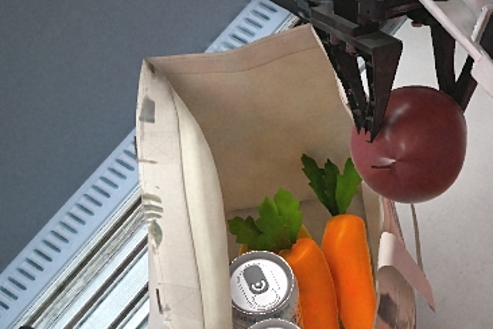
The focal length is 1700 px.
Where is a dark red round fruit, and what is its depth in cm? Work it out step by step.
Pixel: (424, 123)
Endpoints: (369, 186), (457, 104)
Size in pixels = sqrt((457 - 369)^2 + (186 - 104)^2) = 120 px
Real size: about 7.6 cm
Distance = focal length * real size / size in pixels = 1700 * 7.6 / 120 = 107.7 cm
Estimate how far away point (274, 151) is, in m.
1.387
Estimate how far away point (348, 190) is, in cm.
135.9
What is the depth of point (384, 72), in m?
0.996
